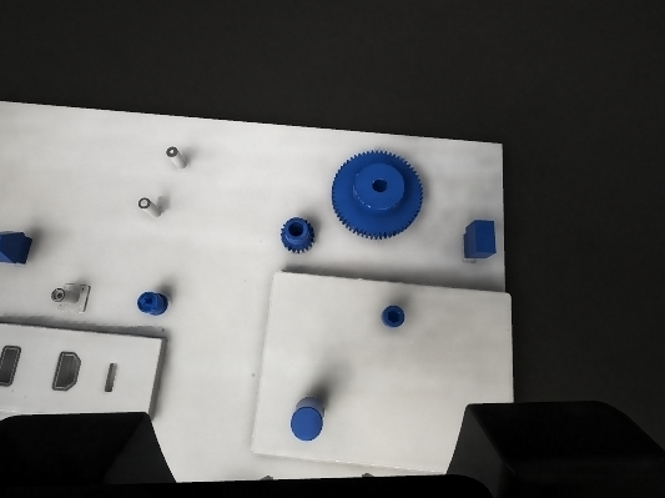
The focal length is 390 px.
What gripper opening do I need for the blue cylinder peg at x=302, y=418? Maybe 15 millimetres.
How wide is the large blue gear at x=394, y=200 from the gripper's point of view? Looks like 62 millimetres.
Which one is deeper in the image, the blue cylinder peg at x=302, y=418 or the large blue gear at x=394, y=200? The large blue gear is farther.
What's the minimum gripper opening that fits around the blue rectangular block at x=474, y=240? The blue rectangular block at x=474, y=240: about 20 millimetres.
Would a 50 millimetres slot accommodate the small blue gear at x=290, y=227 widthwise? yep
